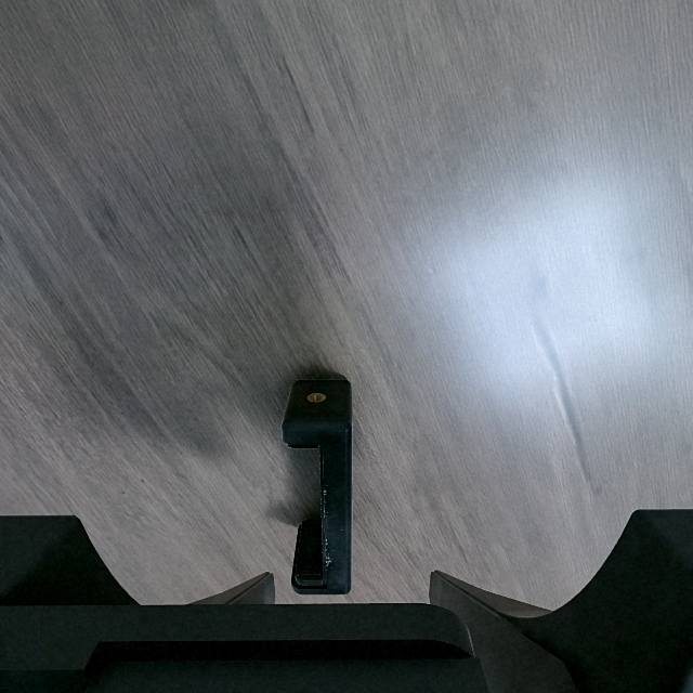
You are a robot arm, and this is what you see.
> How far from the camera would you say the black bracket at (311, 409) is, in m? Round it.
0.15 m.
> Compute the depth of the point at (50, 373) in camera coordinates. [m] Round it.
0.18 m.
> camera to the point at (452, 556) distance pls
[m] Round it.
0.22 m.
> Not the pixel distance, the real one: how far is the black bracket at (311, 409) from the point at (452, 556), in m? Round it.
0.12 m.
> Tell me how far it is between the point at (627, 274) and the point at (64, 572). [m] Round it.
0.19 m.
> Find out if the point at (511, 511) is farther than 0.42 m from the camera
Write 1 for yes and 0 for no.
0
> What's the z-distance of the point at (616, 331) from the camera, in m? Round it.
0.17 m.
